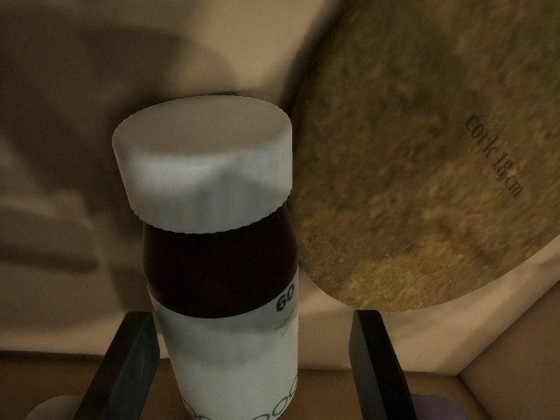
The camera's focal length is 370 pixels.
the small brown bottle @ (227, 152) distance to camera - 78 millimetres.
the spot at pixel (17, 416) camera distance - 130 millimetres.
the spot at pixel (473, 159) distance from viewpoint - 154 millimetres.
